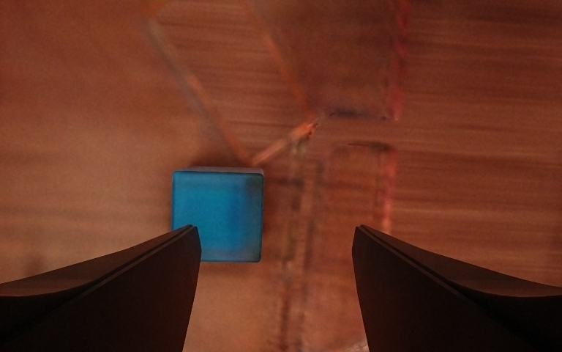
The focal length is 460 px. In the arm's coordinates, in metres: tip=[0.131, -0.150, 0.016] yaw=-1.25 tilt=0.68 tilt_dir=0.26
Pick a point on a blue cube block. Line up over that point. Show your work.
Blue cube block: pixel (221, 198)
Where the gripper would land: (271, 206)
Gap right in the picture: about -0.017 m
Gap up in the picture: about 0.008 m
Picture right, in the arm's axes = (cos(yaw), sin(yaw)) = (cos(-1.25), sin(-1.25)) = (0.315, -0.949)
Picture up, in the arm's axes = (-sin(yaw), cos(yaw)) = (0.949, 0.315)
Move = gap right * picture right + gap up * picture up = -0.017 * (0.315, -0.949) + 0.008 * (0.949, 0.315) = (0.002, 0.019) m
New position = tip + move = (0.131, -0.150) + (0.002, 0.019) = (0.133, -0.131) m
Length of the move = sqrt(0.002^2 + 0.019^2) = 0.019 m
Lined up to begin with (within 0.02 m)? 0.019 < 0.02, so yes
